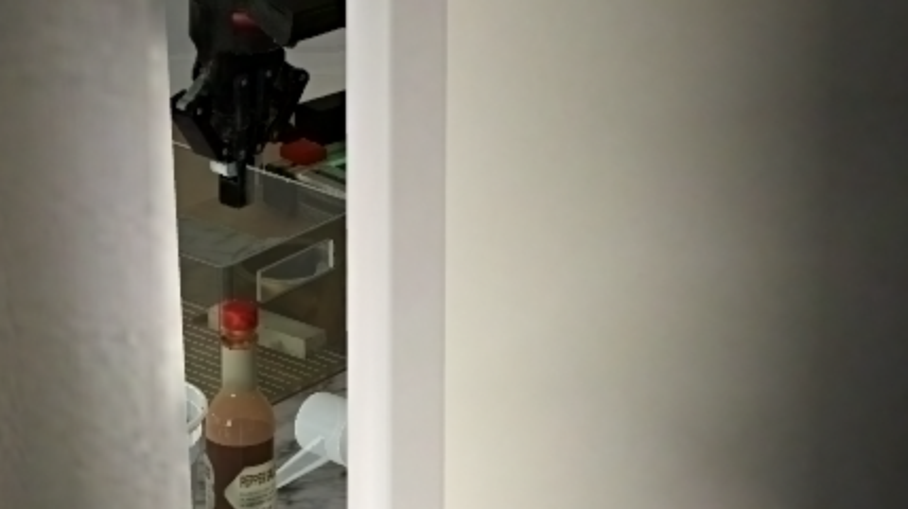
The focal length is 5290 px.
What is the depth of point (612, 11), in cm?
215.4
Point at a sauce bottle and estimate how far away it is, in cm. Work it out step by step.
Location: (238, 440)
Endpoints: (205, 439), (275, 437)
Span in pixels = √((275 - 205)² + (439 - 437)²) = 70 px
Actual span ≈ 4.8 cm
Depth = focal length × actual span / span in pixels = 5290 × 4.8 / 70 = 362.7 cm
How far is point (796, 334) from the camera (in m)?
2.223
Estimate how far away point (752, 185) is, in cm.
219.3
